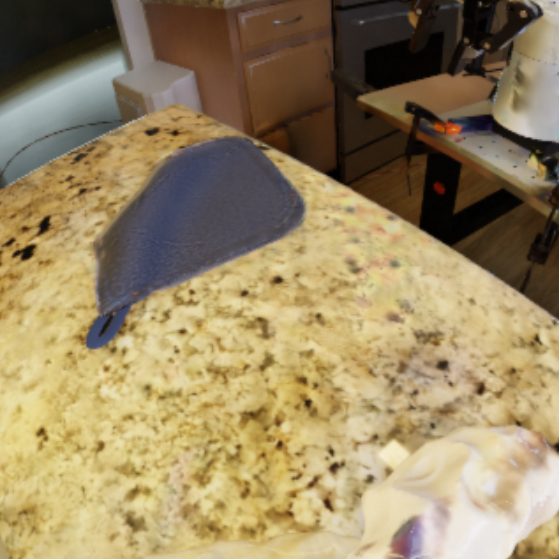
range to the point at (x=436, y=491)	17.3cm
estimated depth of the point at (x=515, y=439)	19.0cm
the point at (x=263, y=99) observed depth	148.8cm
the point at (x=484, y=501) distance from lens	16.8cm
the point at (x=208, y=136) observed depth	51.5cm
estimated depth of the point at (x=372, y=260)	34.3cm
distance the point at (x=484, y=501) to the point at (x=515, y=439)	3.7cm
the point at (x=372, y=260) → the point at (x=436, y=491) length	19.8cm
